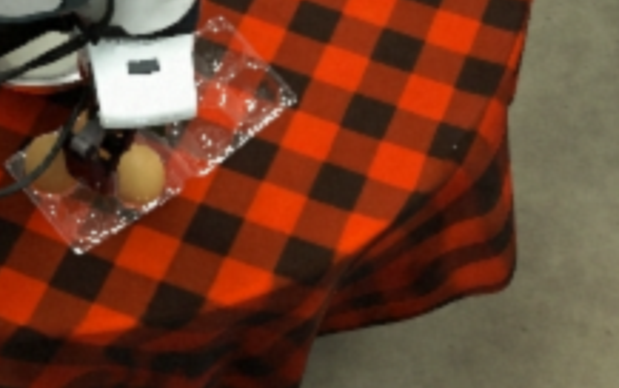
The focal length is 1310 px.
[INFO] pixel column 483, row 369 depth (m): 1.87
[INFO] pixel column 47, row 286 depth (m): 1.05
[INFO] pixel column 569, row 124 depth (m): 2.10
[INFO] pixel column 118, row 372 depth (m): 1.14
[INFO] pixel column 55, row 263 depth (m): 1.06
